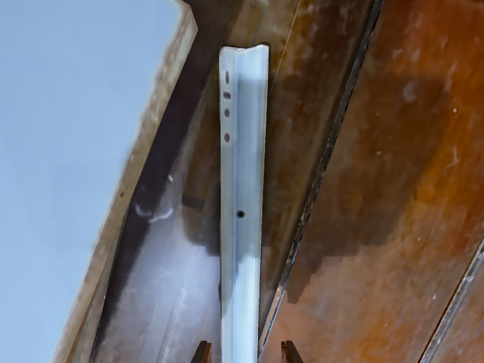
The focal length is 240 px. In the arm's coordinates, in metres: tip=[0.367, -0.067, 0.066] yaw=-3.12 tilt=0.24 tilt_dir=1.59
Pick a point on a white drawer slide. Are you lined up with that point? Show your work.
White drawer slide: pixel (243, 263)
Where the gripper would land: (245, 322)
Error right in the image ≈ -0.001 m
Error up in the image ≈ 0.047 m
Image right, in the arm's axes = (cos(yaw), sin(yaw)) = (cos(-3.12), sin(-3.12)) = (-1.000, -0.022)
Image up, in the arm's axes = (-sin(yaw), cos(yaw)) = (0.022, -1.000)
Move = error right × image right + error up × image up = -0.001 × (-1.000, -0.022) + 0.047 × (0.022, -1.000) = (0.002, -0.047) m
Target = tip + move = (0.367, -0.067) + (0.002, -0.047) = (0.369, -0.114) m
Length of the move = √(0.002² + (-0.047)²) = 0.047 m
Lined up (within 0.02 m)? 0.047 ≥ 0.02, so no
